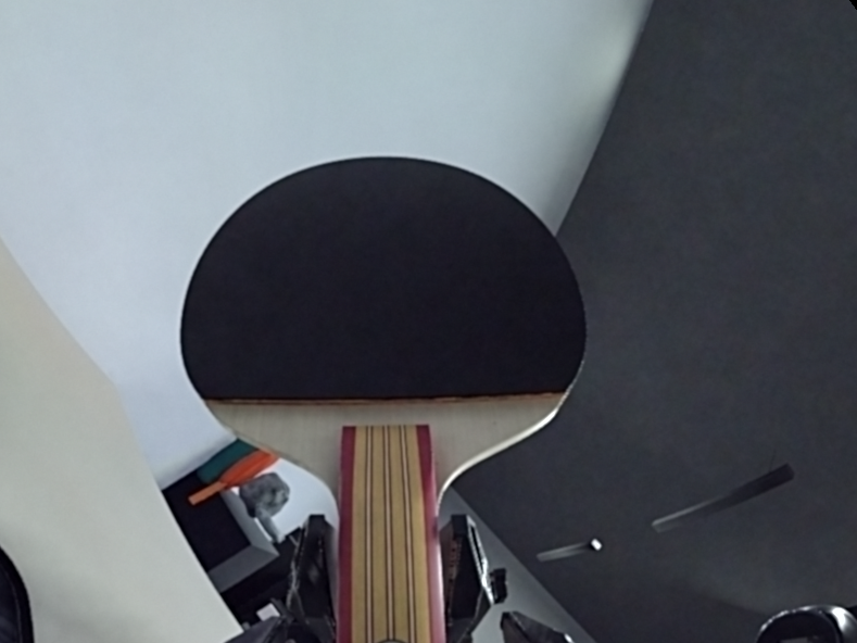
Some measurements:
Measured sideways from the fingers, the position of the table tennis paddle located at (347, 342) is 0.014 m left.
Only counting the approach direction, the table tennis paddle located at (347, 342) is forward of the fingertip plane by 0.047 m.
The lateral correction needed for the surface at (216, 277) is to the left.
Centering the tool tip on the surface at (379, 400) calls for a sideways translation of 0.004 m left.
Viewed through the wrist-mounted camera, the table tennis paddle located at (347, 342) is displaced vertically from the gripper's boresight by 0.062 m up.
